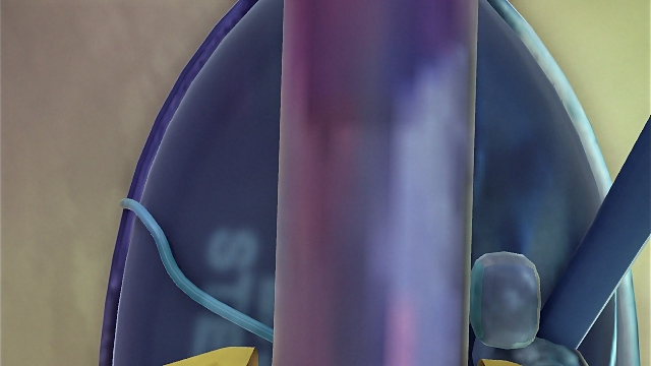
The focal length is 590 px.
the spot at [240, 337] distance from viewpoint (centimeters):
14.9
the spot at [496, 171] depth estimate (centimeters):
14.7
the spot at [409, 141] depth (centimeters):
7.3
